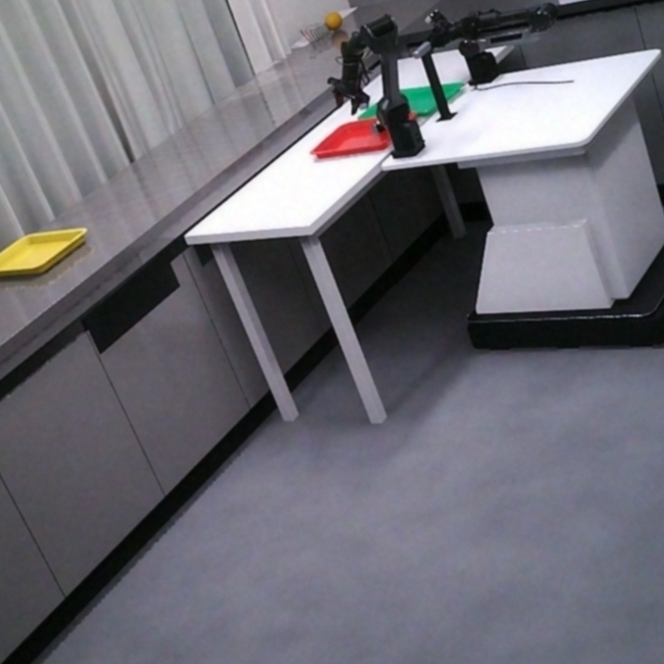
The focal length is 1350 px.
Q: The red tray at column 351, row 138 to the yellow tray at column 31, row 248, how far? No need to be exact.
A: The real-world distance between the red tray at column 351, row 138 and the yellow tray at column 31, row 248 is approximately 1.1 m.
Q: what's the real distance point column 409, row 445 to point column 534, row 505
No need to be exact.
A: Straight-line distance, point column 409, row 445 to point column 534, row 505: 0.6 m.
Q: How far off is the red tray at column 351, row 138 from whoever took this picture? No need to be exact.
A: From the viewpoint of this photo, the red tray at column 351, row 138 is 4.5 m away.
